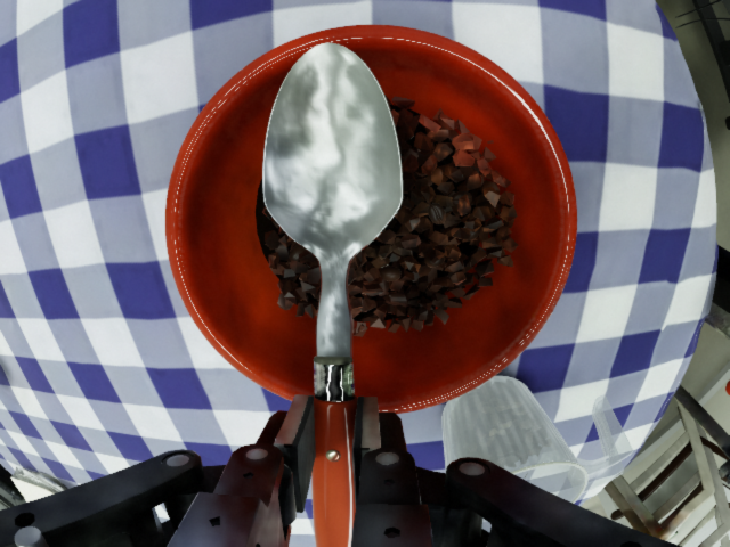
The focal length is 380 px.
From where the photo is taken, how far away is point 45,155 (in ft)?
0.543

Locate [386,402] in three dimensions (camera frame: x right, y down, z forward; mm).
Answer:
(10, 61, 171)

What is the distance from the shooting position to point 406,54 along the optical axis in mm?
111

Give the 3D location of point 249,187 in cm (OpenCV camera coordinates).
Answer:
(-5.4, -4.0, 16.5)

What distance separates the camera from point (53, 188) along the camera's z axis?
0.175 metres

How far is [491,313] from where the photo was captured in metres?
0.174

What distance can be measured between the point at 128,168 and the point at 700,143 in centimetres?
34.9

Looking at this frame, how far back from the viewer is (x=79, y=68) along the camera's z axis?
0.480 ft

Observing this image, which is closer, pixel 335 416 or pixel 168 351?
pixel 335 416

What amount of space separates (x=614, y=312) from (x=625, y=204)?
0.077 metres

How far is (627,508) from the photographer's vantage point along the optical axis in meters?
0.958

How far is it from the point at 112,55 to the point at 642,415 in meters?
0.484

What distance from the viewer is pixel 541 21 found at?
14.4 cm

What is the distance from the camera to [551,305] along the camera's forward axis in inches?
5.76

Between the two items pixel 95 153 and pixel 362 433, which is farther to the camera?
pixel 95 153

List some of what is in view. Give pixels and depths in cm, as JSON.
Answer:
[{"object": "dark brown chunks", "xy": [431, 168], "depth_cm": 15.0}, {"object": "red handled spoon", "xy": [330, 215], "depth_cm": 11.7}, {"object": "chair", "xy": [678, 478], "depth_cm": 104.0}]

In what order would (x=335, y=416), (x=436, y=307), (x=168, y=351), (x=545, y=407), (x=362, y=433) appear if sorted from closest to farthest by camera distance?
(x=362, y=433)
(x=335, y=416)
(x=436, y=307)
(x=168, y=351)
(x=545, y=407)

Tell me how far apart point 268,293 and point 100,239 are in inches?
4.63
